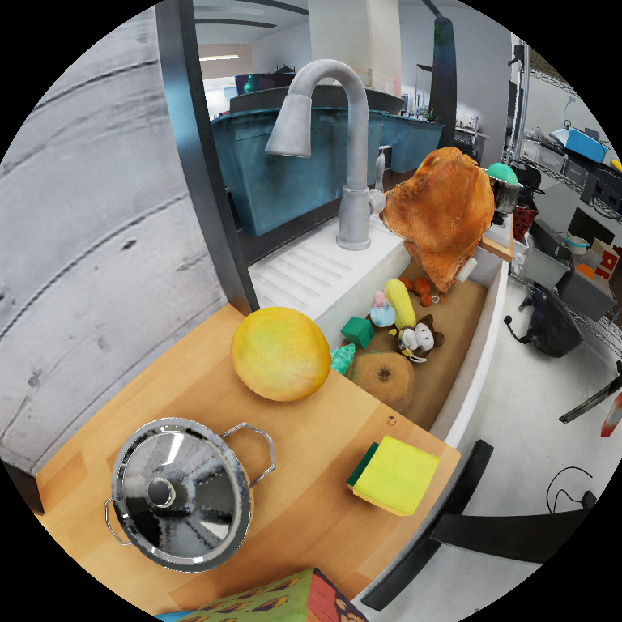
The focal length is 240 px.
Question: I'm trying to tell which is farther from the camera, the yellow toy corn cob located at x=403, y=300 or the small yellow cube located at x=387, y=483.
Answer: The yellow toy corn cob

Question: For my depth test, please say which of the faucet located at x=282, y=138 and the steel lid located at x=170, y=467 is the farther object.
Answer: The faucet

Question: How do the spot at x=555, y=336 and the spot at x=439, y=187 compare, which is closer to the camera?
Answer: The spot at x=439, y=187

